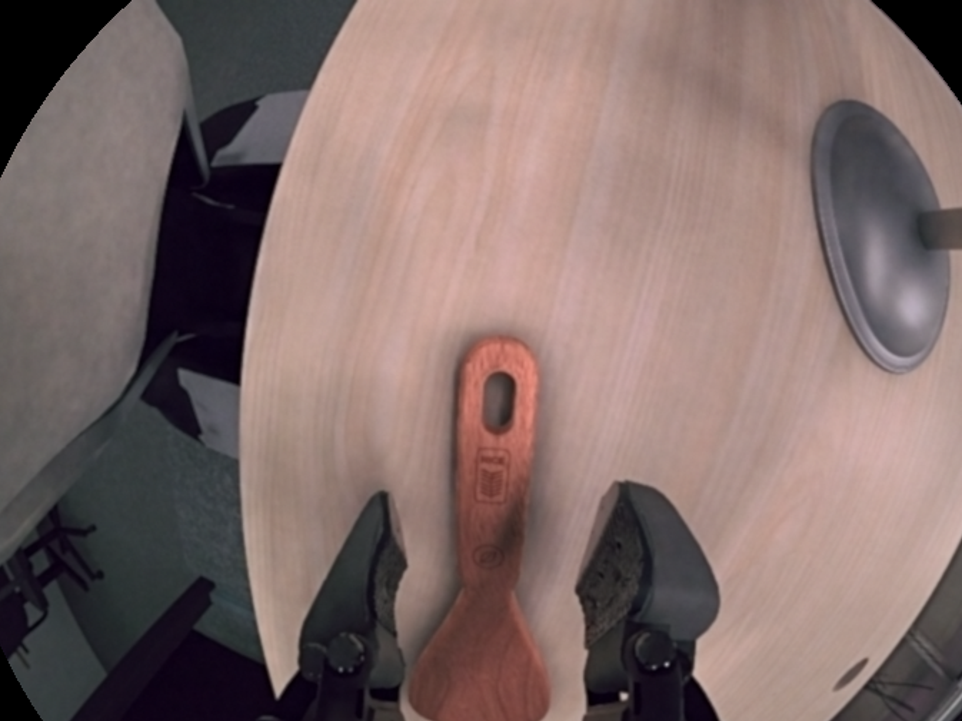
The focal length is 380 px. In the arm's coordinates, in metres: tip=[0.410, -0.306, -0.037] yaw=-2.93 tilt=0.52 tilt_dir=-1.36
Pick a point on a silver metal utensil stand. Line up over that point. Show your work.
Silver metal utensil stand: at (852, 175)
Spot straight below the gripper: (497, 472)
Offset right in the image ≈ 0.155 m
Offset up in the image ≈ 0.127 m
Image right, in the arm's axes = (cos(yaw), sin(yaw)) = (cos(-2.93), sin(-2.93)) = (-0.978, -0.210)
Image up, in the arm's axes = (-sin(yaw), cos(yaw)) = (0.210, -0.978)
Move = offset right · image right + offset up · image up = 0.155 · (-0.978, -0.210) + 0.127 · (0.210, -0.978) = (-0.125, -0.157) m
Goal = tip + move = (0.410, -0.306) + (-0.125, -0.157) = (0.285, -0.463) m
Length of the move = √((-0.125)² + (-0.157)²) = 0.201 m
Lined up before moving (within 0.02 m)? 0.201 ≥ 0.02, so no
